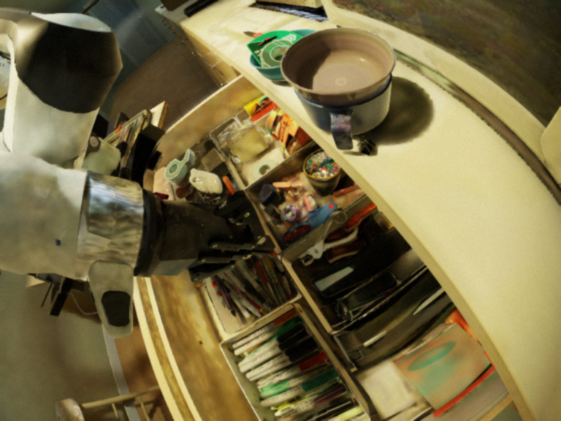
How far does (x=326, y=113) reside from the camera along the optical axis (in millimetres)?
219

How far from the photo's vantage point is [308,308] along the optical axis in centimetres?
37.9

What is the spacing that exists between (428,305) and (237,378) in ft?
1.007

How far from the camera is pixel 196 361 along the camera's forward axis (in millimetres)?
318

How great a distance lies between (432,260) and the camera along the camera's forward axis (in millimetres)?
178

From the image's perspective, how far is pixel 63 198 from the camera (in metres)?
0.111

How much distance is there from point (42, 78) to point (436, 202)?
0.323 metres

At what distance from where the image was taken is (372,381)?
26.6cm

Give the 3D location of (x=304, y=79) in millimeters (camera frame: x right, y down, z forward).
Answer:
(28, -150, 247)

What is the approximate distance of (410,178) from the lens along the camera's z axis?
0.206m

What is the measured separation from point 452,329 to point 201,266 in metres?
0.317

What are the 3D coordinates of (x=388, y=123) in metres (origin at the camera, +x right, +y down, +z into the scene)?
(0.120, -0.096, 0.238)

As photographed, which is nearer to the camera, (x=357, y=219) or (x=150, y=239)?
(x=150, y=239)

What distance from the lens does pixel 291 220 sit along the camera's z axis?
1.423 feet

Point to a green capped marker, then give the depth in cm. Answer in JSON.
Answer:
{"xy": [294, 391], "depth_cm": 28.7}

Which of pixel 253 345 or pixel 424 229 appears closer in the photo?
pixel 424 229

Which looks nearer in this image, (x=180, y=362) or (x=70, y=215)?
(x=70, y=215)

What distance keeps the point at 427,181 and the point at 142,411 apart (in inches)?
79.09
